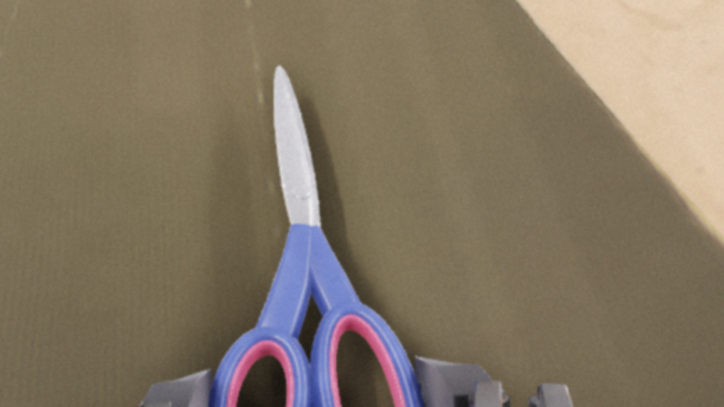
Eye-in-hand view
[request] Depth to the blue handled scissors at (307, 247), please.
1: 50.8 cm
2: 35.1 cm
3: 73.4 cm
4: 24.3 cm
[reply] 4
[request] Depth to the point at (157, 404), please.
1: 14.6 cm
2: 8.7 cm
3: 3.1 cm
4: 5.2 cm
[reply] 1
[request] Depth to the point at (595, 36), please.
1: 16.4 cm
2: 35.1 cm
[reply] 2
